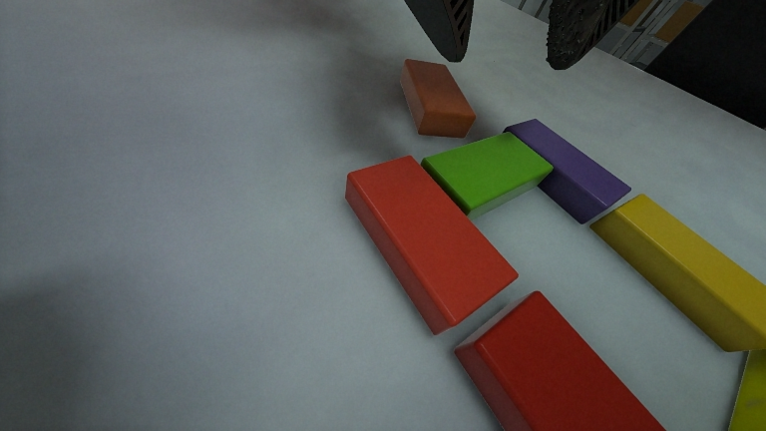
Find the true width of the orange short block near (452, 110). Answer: 32 mm
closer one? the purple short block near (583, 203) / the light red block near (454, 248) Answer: the light red block
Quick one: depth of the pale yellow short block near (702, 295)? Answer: 90 mm
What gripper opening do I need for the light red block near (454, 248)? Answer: 32 mm
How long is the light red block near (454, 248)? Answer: 59 mm
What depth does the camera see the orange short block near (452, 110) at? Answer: 128 mm
